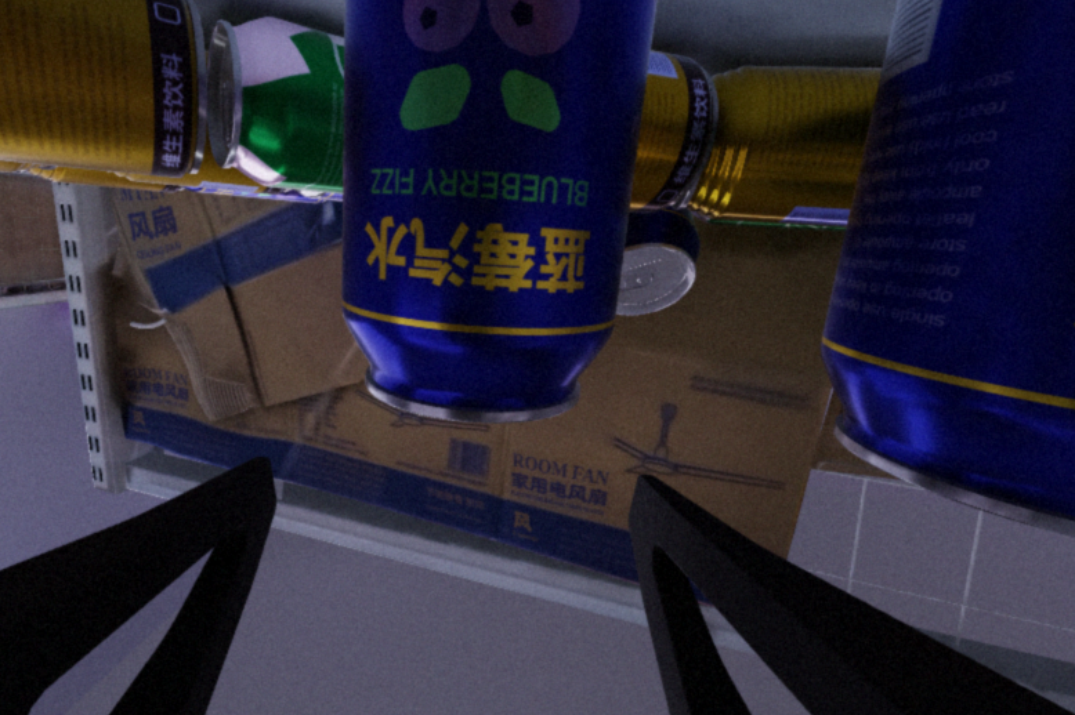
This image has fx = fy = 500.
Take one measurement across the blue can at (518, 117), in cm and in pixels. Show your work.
True span ~ 5.8 cm
Opposite edges: (344, 116), (641, 119)
Span in the image = sqrt((641 - 344)**2 + (119 - 116)**2) = 297 px
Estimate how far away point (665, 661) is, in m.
0.093
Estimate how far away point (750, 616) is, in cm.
6.8
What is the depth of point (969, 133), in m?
0.076
